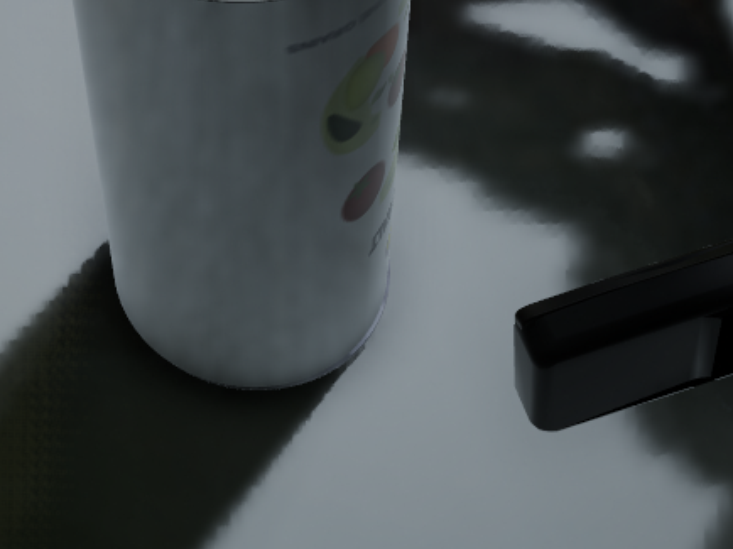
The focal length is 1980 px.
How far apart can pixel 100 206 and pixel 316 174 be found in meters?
0.07

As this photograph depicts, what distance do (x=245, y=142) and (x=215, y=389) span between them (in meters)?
0.07

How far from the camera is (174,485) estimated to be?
0.27 m

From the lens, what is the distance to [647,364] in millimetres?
223

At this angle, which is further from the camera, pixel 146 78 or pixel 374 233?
pixel 374 233

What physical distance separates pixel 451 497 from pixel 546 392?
57 millimetres

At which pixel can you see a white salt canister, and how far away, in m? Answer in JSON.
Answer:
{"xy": [247, 10], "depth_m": 0.204}

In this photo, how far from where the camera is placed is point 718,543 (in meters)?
0.27

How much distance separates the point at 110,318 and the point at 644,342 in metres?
0.10

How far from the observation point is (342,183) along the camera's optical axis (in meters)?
0.24

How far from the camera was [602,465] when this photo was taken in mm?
277

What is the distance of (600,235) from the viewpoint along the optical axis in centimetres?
29.4

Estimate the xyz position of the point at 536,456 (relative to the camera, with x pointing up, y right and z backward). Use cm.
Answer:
(-2.5, 2.4, -27.8)

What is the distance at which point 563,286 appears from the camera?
0.29m

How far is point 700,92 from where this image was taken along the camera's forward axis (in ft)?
1.02

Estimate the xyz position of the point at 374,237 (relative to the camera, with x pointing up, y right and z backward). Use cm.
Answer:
(0.5, 0.1, -26.2)
